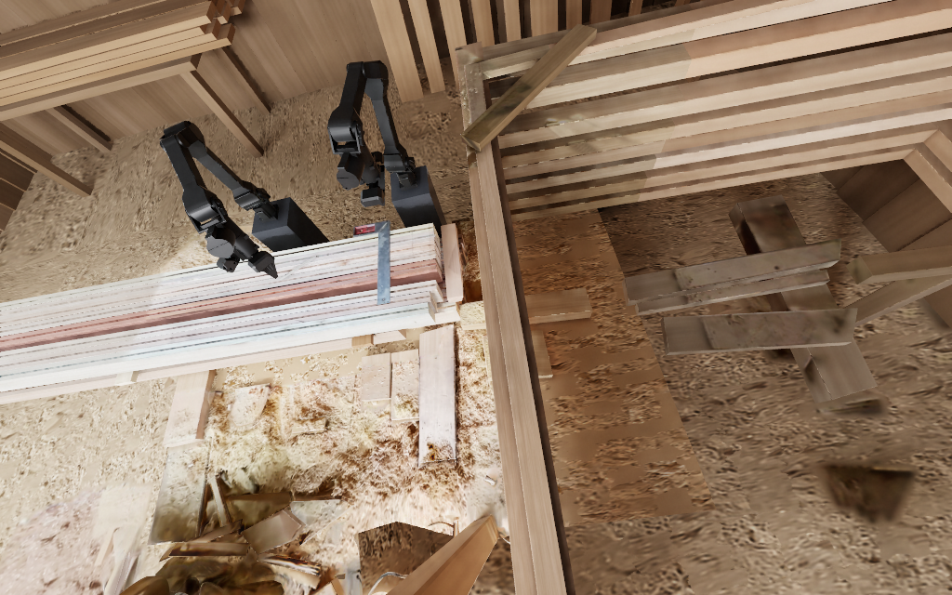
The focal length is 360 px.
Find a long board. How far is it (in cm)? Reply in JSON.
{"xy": [442, 343], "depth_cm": 120.9}
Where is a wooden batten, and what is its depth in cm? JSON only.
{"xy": [538, 80], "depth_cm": 71.9}
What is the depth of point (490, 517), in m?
0.936
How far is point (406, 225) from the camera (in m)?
1.405
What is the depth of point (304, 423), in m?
1.188
